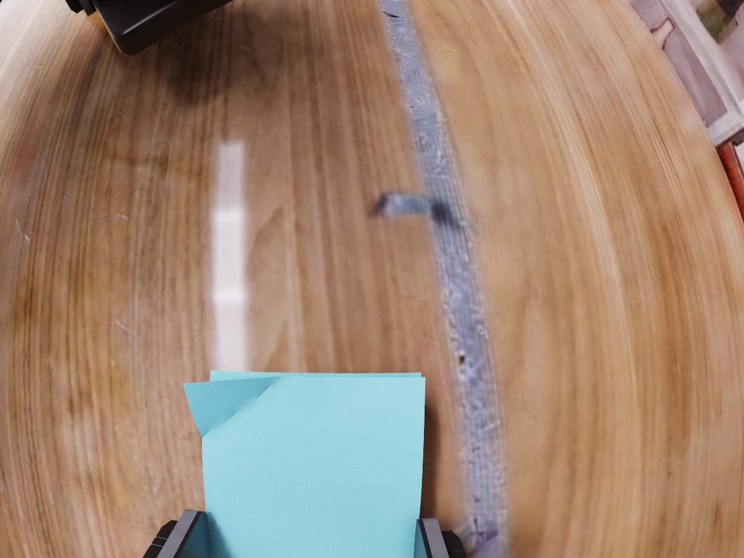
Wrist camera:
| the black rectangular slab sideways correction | Left: 8.0 centimetres |
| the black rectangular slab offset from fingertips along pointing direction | 3.9 centimetres |
